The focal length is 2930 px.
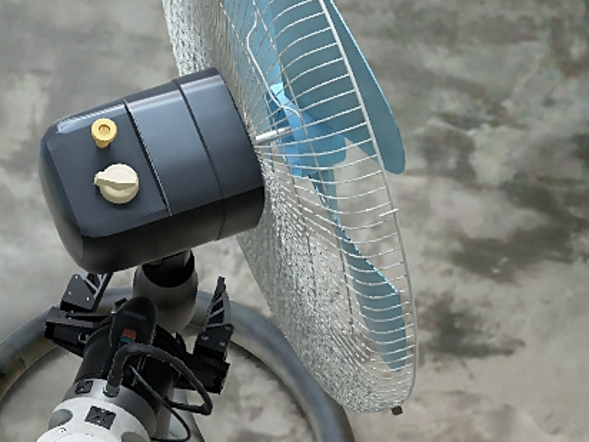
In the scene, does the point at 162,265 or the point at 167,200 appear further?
the point at 162,265

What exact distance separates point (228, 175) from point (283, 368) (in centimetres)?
92.2

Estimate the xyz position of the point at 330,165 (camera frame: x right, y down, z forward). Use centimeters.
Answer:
(2.8, -4.2, 222.1)

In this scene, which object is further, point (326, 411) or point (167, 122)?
point (326, 411)

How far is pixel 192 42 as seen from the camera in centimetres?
223.8

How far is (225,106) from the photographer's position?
7.086ft

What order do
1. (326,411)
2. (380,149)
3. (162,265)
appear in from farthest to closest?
(326,411), (162,265), (380,149)

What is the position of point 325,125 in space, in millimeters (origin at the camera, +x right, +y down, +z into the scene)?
(23, -72, 2192)

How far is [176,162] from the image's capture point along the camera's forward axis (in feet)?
7.028

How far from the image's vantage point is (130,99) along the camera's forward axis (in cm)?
216.1

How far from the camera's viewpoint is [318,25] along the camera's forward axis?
2.086 m

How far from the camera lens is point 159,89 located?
216.8 centimetres

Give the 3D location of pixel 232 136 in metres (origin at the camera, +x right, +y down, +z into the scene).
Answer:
(-0.046, -0.062, 2.153)

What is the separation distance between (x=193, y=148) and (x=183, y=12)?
5.36 inches

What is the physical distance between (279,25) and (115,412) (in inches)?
12.48

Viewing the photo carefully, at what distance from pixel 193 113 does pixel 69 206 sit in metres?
0.115

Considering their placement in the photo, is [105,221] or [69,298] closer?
[105,221]

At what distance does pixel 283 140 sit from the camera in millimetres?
2258

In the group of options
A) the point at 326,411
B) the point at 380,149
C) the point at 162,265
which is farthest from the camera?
the point at 326,411

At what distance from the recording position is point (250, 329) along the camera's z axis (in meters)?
3.054

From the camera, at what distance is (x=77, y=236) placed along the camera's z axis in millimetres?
2134

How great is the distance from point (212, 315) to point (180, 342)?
0.218 metres

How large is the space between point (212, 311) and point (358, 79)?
0.343m
